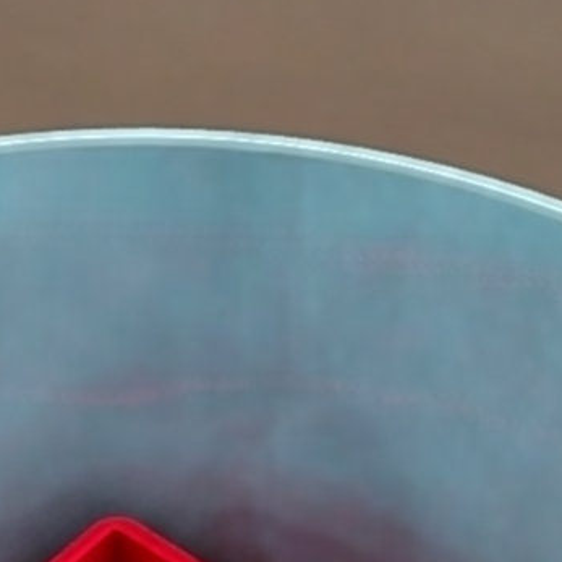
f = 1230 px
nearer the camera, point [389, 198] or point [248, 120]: point [389, 198]
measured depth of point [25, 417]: 8 centimetres
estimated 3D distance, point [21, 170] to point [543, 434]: 3 centimetres
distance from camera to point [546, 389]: 7 centimetres
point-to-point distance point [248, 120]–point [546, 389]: 17 centimetres
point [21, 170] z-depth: 7 centimetres
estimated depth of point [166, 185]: 7 centimetres
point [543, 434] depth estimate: 7 centimetres
